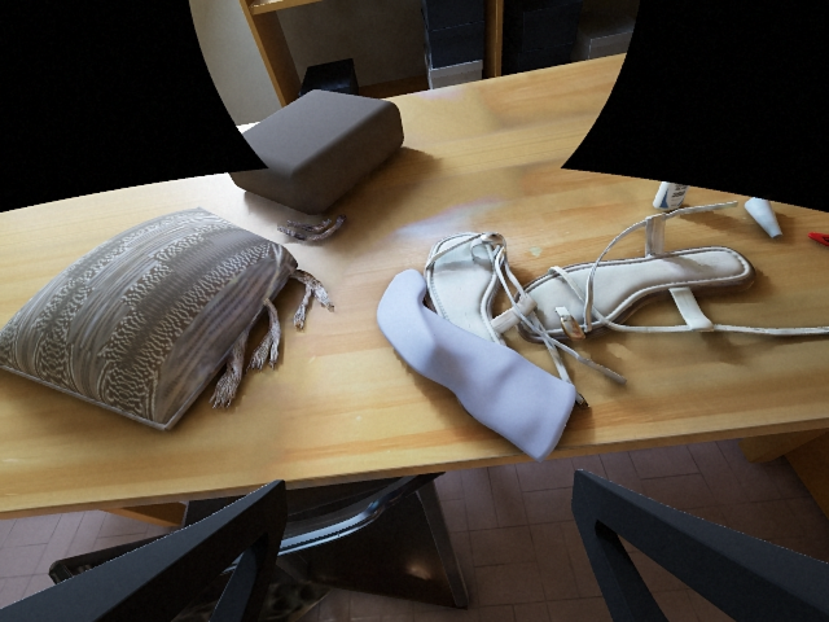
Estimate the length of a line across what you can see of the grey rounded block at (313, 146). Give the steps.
Actual span ≈ 25.3 cm
Endpoints: (256, 194), (372, 98)
Span in the image = √((372 − 256)² + (194 − 98)²) = 151 px
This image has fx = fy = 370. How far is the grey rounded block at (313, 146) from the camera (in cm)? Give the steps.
Distance from the camera = focal length × actual span / span in the image = 370 × 25.3 / 151 = 62.0 cm
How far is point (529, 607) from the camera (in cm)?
85.7
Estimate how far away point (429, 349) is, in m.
0.344
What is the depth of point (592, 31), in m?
1.359
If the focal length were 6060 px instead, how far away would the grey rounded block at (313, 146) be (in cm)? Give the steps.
Distance from the camera = focal length × actual span / span in the image = 6060 × 25.3 / 151 = 1015.4 cm
